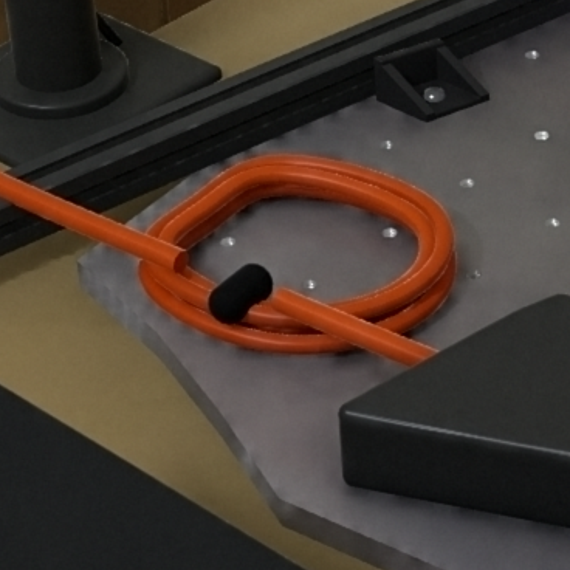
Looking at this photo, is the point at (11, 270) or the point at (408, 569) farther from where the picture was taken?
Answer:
point at (11, 270)
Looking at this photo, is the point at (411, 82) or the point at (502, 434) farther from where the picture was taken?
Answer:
point at (411, 82)
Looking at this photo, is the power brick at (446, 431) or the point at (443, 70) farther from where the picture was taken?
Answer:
point at (443, 70)
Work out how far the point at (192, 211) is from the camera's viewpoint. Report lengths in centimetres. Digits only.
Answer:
103.4
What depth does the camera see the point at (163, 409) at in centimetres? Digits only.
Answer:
98.7
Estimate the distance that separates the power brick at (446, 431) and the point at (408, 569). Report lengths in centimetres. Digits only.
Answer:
4.4
